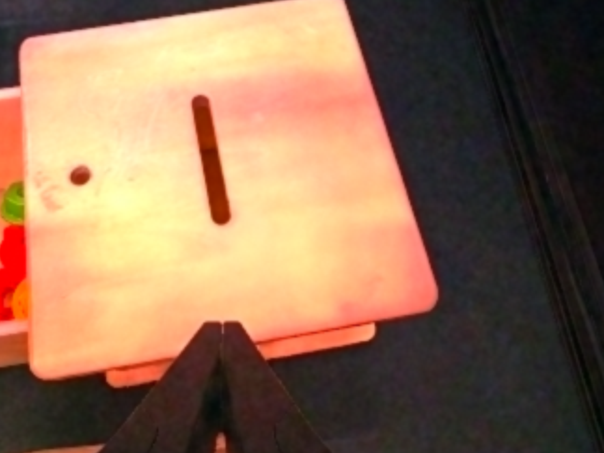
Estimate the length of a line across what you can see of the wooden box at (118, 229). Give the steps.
Real span ≈ 18.3 cm
Edge pixels: (87, 28), (142, 383)
Span in the image = √((142 − 87)² + (383 − 28)²) = 359 px
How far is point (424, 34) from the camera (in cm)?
35.1
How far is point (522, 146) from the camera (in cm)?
30.1
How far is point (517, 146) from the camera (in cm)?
31.4
